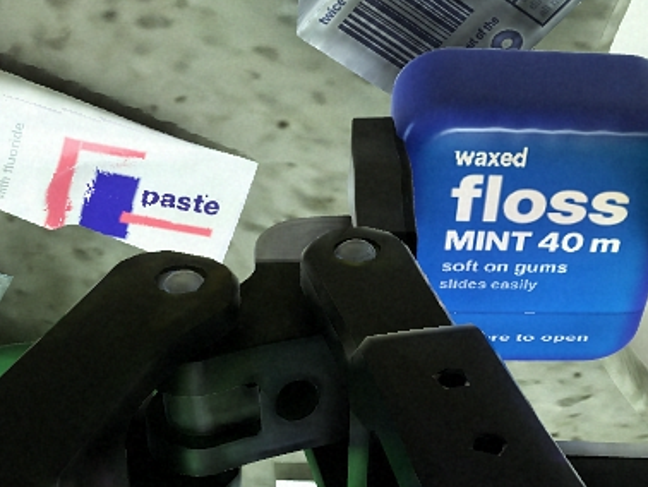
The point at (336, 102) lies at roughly 24.3 centimetres from the camera.
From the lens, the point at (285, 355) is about 12.4 centimetres away.
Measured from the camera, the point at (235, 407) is 12.7 centimetres away.
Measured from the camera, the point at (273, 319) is 12.6 centimetres away.
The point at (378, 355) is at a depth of 10.3 centimetres.
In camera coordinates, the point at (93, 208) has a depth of 26.2 centimetres.
